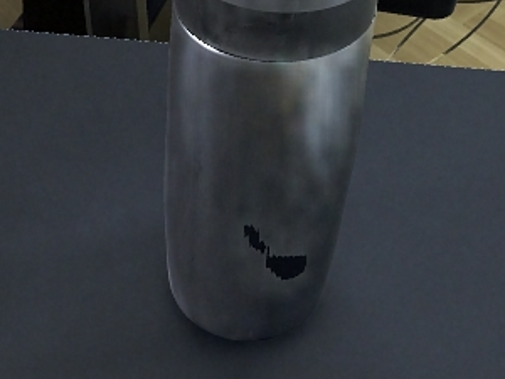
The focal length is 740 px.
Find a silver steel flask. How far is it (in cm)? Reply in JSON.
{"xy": [243, 197], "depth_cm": 31.5}
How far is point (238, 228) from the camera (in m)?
0.33
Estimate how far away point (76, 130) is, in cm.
51.1
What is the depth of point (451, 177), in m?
0.49
